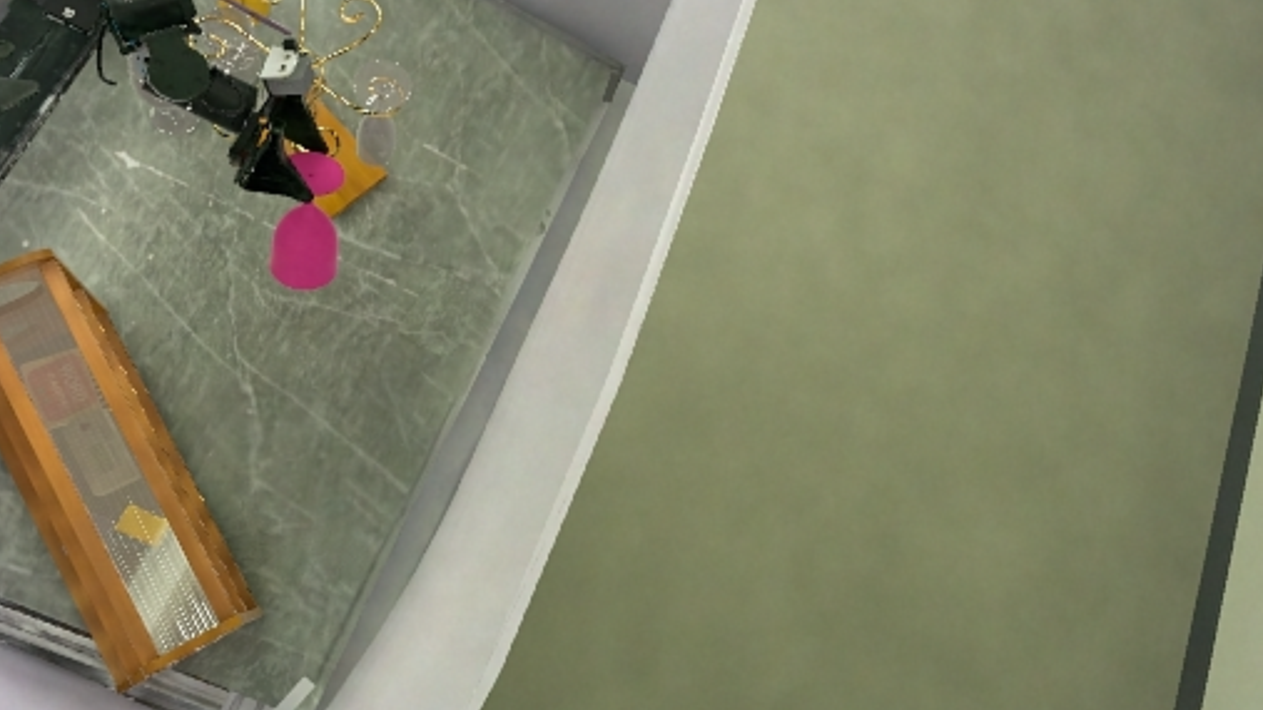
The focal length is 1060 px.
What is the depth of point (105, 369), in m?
1.21
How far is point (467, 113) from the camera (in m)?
1.72
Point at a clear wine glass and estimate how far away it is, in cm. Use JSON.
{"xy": [382, 88], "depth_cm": 134.8}
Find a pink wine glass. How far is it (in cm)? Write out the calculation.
Position in the image: (317, 250)
Opposite edges: (271, 244), (338, 244)
Apparent size = 338 − 271 = 67 px
Physical size ≈ 7.9 cm
Distance = focal length × physical size / apparent size = 1060 × 7.9 / 67 = 125.0 cm
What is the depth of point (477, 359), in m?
1.62
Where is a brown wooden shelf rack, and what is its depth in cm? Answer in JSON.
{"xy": [78, 472], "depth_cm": 118.3}
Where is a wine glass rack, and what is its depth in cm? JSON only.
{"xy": [354, 185], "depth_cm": 161.7}
